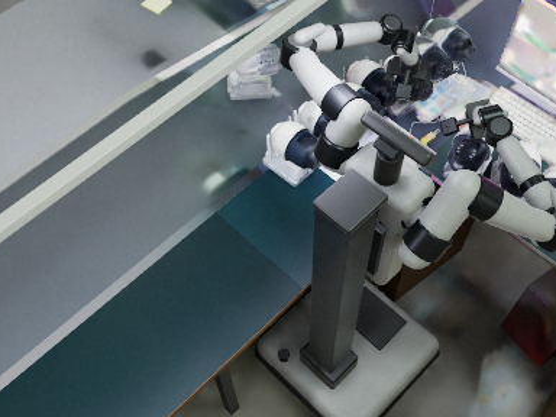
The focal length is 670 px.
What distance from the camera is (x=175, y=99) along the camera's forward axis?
3.964 ft

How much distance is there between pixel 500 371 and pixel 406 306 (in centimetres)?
41.1

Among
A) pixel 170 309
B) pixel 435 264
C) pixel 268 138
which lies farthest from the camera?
pixel 435 264

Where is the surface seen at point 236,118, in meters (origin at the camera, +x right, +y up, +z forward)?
(-0.138, 0.302, 2.218)

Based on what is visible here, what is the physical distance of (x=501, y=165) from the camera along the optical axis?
1.920m

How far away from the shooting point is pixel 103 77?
2330 millimetres

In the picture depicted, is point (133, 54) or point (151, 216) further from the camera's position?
point (133, 54)

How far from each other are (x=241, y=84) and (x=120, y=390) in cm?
105.5

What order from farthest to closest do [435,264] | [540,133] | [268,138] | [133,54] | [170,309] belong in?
[435,264], [133,54], [540,133], [268,138], [170,309]

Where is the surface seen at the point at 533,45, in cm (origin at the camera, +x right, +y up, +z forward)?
(76.5, 48.8, 200.9)

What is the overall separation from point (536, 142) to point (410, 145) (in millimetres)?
916

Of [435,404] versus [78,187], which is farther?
[435,404]

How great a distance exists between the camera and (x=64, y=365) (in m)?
1.782

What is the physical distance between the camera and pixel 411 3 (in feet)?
8.146

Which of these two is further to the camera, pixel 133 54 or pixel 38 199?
pixel 133 54

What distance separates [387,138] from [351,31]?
1.471 feet

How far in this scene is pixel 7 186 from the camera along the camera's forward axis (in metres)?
2.091

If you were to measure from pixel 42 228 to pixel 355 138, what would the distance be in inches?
40.94

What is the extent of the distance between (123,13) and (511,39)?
4.555 ft

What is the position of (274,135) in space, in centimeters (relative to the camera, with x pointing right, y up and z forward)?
(-1.1, 21.7, 197.3)

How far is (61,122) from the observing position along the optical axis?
222.8cm

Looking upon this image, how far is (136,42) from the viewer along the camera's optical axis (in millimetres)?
2416

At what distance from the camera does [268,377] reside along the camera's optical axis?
247.5 centimetres
